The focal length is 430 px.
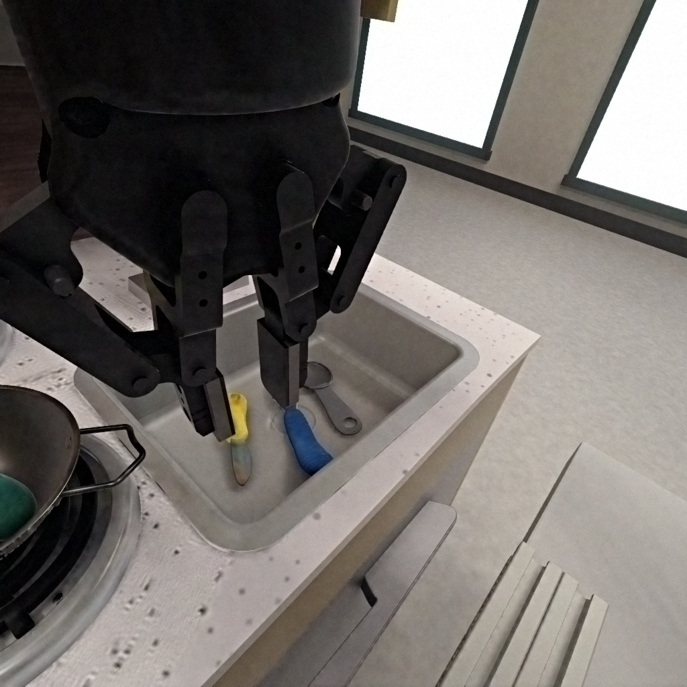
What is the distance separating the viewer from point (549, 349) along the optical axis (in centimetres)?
151.5

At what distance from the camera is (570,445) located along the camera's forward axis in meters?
1.154

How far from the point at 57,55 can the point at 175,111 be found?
0.021 meters

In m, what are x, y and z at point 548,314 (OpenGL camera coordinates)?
(0.810, 0.113, -1.713)

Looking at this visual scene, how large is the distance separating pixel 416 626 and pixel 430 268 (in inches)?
56.30

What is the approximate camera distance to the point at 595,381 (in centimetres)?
140.1

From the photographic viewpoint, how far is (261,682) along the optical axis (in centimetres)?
25.4

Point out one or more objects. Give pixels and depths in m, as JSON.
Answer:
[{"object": "grey spoon", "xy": [319, 386], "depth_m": 0.396}]

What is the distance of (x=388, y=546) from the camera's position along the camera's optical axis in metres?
0.358

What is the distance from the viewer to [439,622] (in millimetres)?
759

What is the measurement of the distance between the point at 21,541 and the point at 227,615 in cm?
8.6

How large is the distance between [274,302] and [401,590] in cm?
27.4

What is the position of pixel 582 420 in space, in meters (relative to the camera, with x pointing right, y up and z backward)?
(0.681, -0.221, -1.238)

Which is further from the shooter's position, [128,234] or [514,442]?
[514,442]

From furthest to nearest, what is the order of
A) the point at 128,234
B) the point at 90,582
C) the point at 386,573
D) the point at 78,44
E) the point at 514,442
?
1. the point at 514,442
2. the point at 386,573
3. the point at 90,582
4. the point at 128,234
5. the point at 78,44

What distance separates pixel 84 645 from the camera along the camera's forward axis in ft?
0.558

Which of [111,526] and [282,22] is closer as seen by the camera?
[282,22]

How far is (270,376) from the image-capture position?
191mm
